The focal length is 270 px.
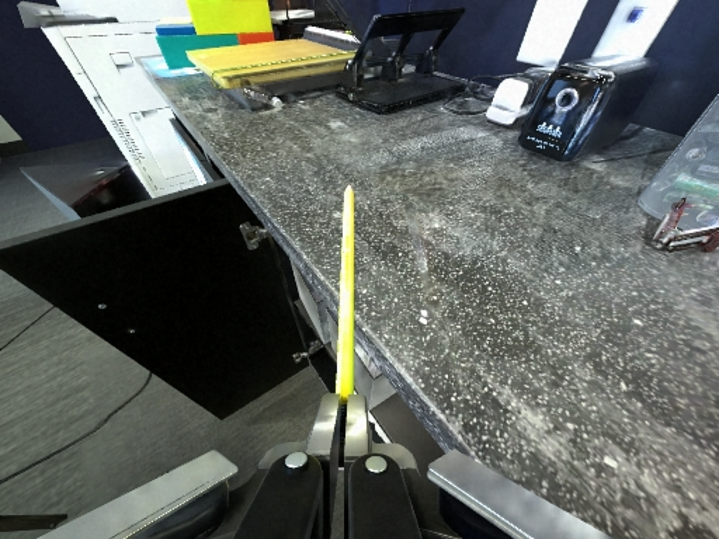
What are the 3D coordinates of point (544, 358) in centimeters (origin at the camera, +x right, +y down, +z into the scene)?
(12.4, 6.0, 18.0)

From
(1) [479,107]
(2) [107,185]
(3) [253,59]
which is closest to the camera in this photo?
(1) [479,107]

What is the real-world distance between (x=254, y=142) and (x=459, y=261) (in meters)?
0.354

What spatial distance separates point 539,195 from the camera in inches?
12.27

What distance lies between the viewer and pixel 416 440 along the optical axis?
47.3cm

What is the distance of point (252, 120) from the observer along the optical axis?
0.471 meters

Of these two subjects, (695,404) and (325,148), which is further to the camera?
(325,148)

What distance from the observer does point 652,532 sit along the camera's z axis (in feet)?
0.406

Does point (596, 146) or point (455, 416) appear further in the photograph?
point (596, 146)

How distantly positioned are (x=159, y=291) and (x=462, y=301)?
475 millimetres

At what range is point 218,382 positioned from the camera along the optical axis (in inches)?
27.27

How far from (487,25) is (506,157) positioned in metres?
0.421

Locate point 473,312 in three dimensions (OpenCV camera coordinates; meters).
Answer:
(0.087, 0.033, 0.204)

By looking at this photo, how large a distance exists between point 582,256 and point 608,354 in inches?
3.95

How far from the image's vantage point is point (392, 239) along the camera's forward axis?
0.260m

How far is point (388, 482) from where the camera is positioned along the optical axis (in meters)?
0.054

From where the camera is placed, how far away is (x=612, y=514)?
5.04 inches

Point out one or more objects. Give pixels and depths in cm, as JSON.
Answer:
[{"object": "yellow rectangular slab", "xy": [253, 80], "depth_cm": 48.0}, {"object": "clip", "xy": [711, 233], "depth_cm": 23.3}, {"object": "black electric pencil sharpener", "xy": [593, 96], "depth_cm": 30.5}, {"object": "open cupboard door", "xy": [207, 267], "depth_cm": 46.8}, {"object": "yellow pencil", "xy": [348, 327], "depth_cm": 12.8}]
